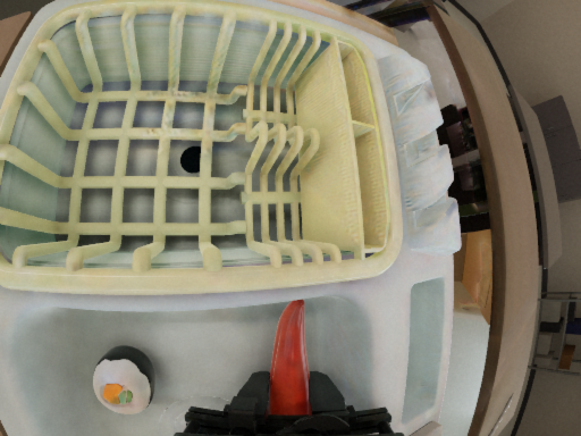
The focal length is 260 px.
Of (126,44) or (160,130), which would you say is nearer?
(126,44)

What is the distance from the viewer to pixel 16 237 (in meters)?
0.064

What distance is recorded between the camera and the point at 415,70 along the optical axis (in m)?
0.118

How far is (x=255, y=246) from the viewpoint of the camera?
10.7 centimetres

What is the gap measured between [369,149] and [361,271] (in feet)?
0.191

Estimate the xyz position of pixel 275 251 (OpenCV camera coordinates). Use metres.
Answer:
(-0.005, 0.012, 0.088)

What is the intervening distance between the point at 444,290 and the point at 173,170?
0.174 metres

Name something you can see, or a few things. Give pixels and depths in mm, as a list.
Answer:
- yellow dish rack [368, 193]: 117 mm

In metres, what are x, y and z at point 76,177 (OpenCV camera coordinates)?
(-0.114, -0.022, 0.102)

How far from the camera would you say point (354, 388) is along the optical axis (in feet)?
0.378

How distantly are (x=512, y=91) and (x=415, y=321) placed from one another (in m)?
1.190

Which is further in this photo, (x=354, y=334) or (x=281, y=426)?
(x=354, y=334)

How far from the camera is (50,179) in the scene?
8.7cm

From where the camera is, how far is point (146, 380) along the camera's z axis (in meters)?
0.094

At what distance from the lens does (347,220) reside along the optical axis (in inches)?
4.19

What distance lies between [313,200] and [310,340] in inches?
3.68

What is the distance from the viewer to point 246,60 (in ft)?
0.437

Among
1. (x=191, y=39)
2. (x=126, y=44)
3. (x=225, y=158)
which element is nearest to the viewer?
(x=126, y=44)
